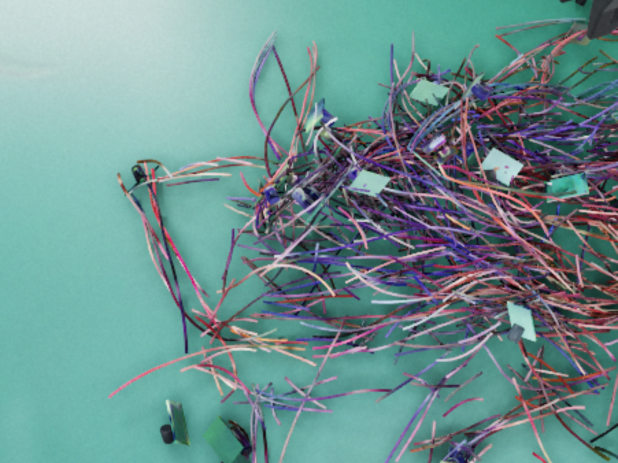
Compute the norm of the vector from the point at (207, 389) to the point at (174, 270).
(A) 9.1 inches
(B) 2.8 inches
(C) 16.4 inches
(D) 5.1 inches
(B) 2.8 inches
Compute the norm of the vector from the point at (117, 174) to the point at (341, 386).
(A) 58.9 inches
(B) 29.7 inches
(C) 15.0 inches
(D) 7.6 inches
(D) 7.6 inches
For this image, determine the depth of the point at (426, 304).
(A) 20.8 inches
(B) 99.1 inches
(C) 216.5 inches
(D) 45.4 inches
(A) 20.8 inches
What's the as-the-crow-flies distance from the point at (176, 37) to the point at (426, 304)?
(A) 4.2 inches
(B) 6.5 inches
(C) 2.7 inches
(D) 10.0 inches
(D) 10.0 inches
